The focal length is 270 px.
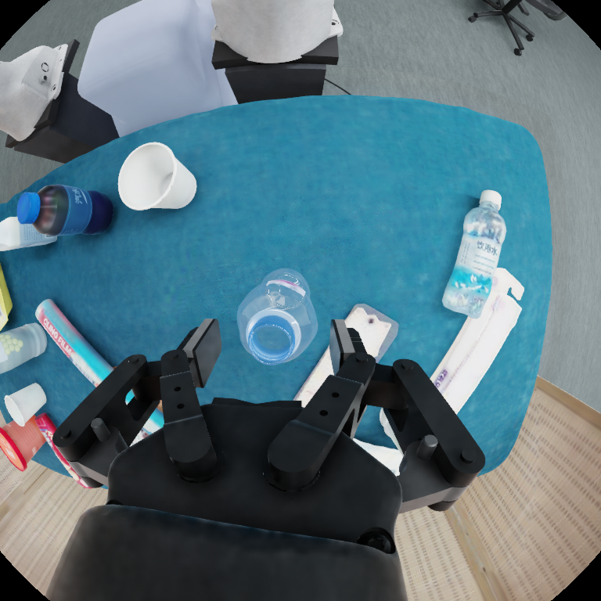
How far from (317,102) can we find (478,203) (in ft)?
0.852

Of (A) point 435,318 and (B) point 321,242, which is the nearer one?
(B) point 321,242

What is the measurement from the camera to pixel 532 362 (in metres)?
0.360

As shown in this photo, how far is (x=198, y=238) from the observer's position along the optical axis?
0.316 metres

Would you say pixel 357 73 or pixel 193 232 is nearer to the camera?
pixel 193 232

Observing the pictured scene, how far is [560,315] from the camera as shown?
1137 millimetres

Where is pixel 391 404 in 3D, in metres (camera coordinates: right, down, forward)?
(0.038, 0.044, 0.103)

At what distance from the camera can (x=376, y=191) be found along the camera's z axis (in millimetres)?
306

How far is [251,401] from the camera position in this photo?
36.1 centimetres

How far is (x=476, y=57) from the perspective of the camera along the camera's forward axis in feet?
2.732

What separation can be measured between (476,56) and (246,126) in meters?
1.657

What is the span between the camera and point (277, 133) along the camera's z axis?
0.290 metres

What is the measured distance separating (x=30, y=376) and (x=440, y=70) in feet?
6.301

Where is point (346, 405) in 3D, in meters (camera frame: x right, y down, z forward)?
(0.014, 0.031, 0.076)

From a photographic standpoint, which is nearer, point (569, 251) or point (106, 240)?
point (106, 240)

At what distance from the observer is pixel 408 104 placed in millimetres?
279

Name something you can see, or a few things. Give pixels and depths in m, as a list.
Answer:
- white cup (174, 188): 0.236 m
- dark bottle (61, 202): 0.199 m
- plastic food wrap roll (71, 341): 0.307 m

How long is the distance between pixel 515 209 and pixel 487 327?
193mm
